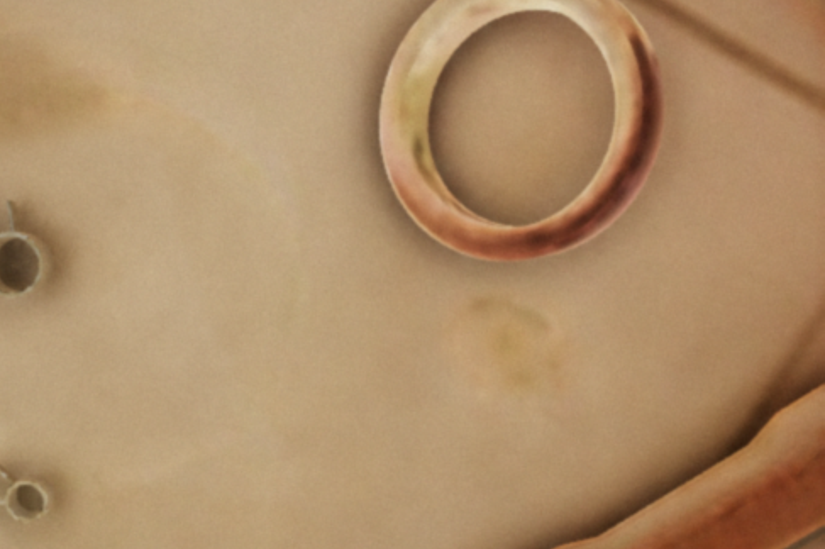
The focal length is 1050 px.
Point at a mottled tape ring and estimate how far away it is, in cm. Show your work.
Position in the image: (441, 22)
Opposite edges: (379, 122), (664, 122)
Apparent size = 664 - 379 = 285 px
True size ≈ 5.7 cm
Depth = focal length × true size / apparent size = 1050 × 5.7 / 285 = 21.0 cm
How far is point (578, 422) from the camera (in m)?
0.241
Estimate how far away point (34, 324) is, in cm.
24.0
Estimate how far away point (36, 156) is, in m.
0.235
